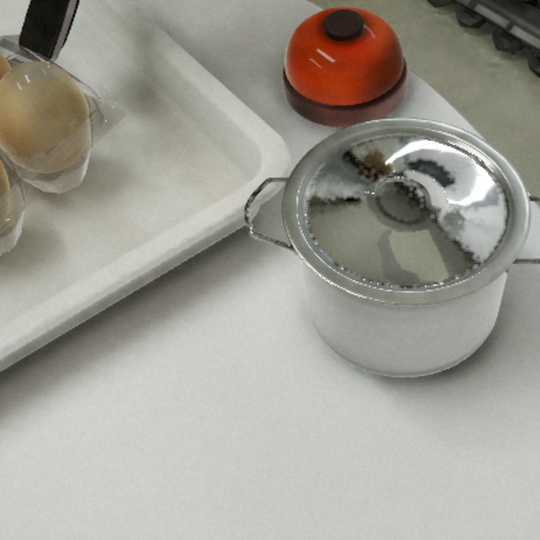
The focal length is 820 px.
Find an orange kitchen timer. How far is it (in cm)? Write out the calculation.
Position in the image: (346, 81)
Edge pixels: (282, 66), (407, 66)
Apparent span = 407 - 282 = 125 px
Physical span ≈ 6.9 cm
Distance from the camera = focal length × physical span / apparent span = 820 × 6.9 / 125 = 45.3 cm
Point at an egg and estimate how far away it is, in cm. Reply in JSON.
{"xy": [60, 107], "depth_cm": 37.7}
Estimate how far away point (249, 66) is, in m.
0.485
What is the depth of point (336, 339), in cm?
35.3
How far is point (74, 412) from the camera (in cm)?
35.6
